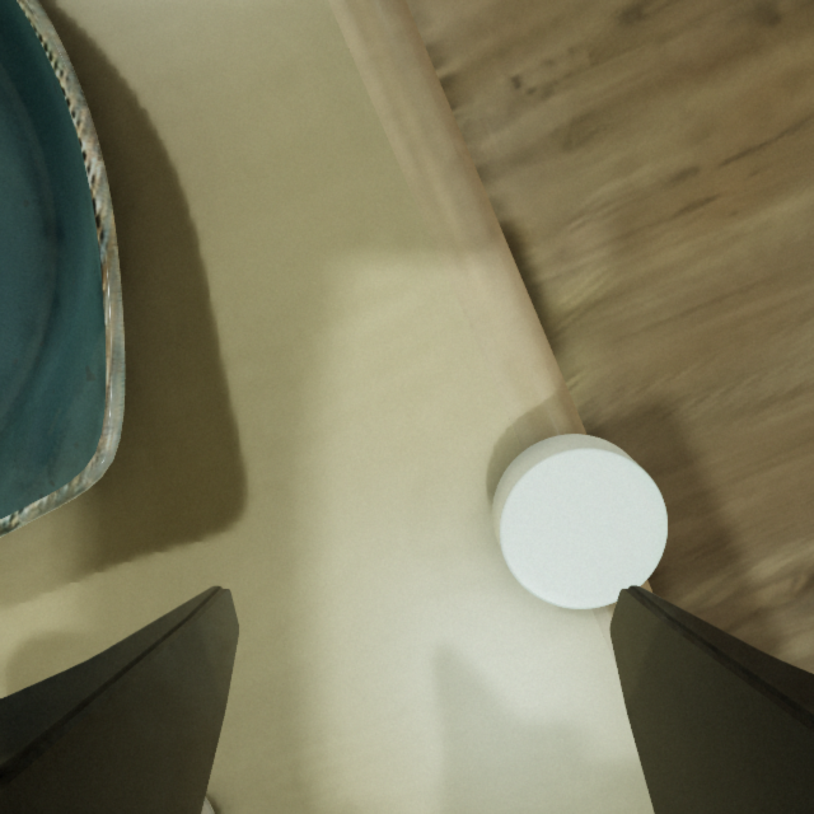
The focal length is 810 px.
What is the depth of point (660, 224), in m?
0.961
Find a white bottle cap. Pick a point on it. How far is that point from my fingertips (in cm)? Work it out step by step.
Where the fingertips would meet: pixel (424, 605), depth ~ 12.6 cm
White bottle cap: pixel (585, 499), depth ~ 21.0 cm
Ahead = object depth - fingertip depth = 21.0 - 12.6 = 8.4 cm
Right of the fingertips ~ 4.3 cm
Down from the fingertips ~ -0.7 cm
Distance = sqrt(ahead**2 + right**2 + down**2) = sqrt(8.4**2 + 4.3**2 + (-0.7)**2) = 9.5 cm
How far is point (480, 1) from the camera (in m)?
0.917
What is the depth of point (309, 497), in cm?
22.7
